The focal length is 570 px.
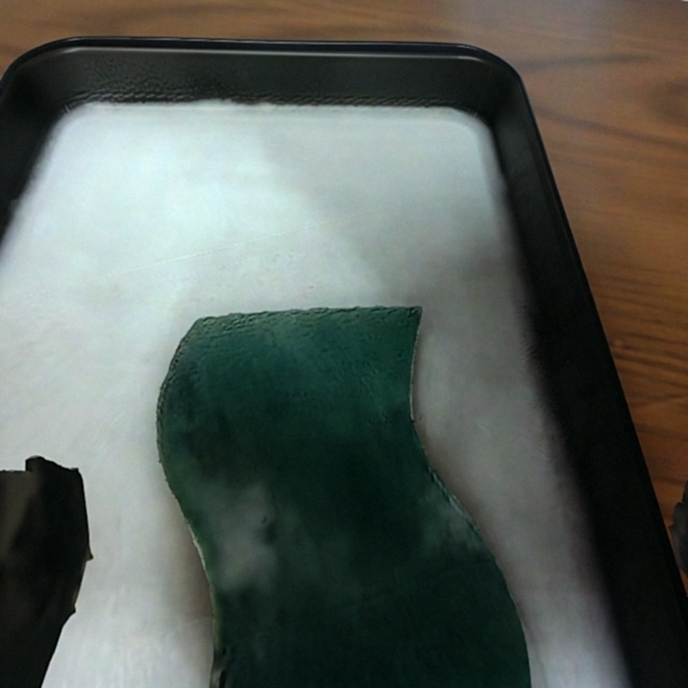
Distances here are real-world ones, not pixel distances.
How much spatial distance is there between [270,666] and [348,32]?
0.297 meters

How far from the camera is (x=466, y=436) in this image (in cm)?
15.6

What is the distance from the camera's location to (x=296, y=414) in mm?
140

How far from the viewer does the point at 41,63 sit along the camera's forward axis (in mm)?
210

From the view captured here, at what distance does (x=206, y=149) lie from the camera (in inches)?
8.60

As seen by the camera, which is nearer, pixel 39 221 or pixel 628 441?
pixel 628 441

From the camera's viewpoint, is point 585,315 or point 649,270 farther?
point 649,270

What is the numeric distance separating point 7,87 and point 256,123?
0.087m

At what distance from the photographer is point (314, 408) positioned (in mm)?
141

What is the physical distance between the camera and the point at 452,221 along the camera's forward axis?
0.658 ft

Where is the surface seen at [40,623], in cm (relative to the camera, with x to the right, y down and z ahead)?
(-3.8, 3.5, 7.2)

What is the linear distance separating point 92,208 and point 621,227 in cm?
20.0

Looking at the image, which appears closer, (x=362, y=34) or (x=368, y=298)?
(x=368, y=298)

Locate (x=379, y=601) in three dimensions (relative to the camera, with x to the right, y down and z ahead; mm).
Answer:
(7, 53, 118)

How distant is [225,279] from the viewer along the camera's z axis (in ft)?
0.602

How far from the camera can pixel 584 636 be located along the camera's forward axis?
0.130 metres

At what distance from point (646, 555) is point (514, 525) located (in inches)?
1.21
